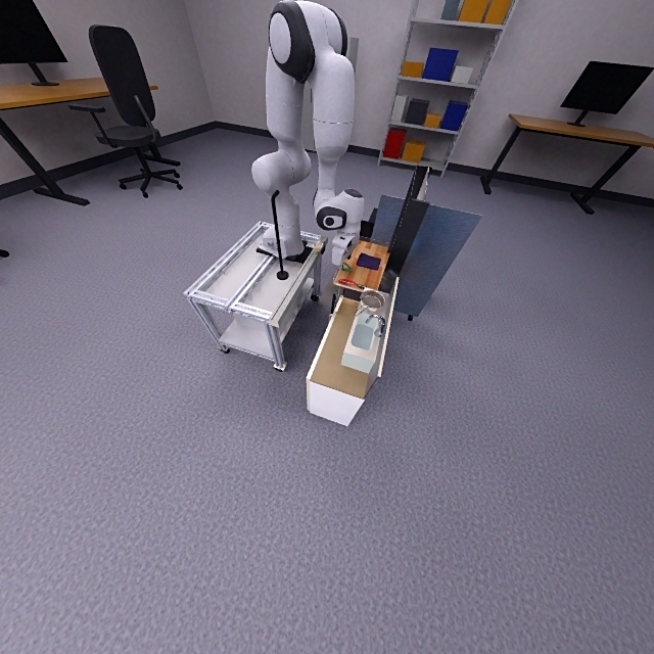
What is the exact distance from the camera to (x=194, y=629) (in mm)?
681

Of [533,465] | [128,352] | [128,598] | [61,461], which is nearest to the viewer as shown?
[128,598]

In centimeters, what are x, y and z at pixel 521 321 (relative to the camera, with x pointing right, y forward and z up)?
(145.8, 158.7, 4.2)

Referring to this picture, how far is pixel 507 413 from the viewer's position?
116.6cm

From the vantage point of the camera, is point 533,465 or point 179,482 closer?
point 179,482

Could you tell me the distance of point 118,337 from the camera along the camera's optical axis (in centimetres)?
128.6

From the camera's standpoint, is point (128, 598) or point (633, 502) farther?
point (633, 502)

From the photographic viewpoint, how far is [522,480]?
0.983 m

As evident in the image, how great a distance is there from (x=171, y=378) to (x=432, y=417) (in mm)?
1429

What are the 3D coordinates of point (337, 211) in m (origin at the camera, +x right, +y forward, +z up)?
(0.038, 0.746, 0.408)

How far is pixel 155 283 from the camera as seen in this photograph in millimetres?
1573

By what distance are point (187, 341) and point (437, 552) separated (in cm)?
158.1

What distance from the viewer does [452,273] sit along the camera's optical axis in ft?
6.167

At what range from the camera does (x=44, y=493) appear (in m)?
0.851

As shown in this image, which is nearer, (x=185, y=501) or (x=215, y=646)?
(x=215, y=646)

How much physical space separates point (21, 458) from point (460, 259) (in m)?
3.062

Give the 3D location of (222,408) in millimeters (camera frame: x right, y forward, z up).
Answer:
(-537, 1085, -416)

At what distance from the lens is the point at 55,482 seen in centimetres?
87.2

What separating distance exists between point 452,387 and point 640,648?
95.7cm

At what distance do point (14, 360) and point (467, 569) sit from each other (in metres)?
2.390

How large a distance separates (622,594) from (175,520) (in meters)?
1.713

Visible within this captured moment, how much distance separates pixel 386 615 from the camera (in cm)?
72.4

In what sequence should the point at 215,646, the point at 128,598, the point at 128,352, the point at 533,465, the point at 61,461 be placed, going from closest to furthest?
the point at 215,646
the point at 128,598
the point at 61,461
the point at 533,465
the point at 128,352
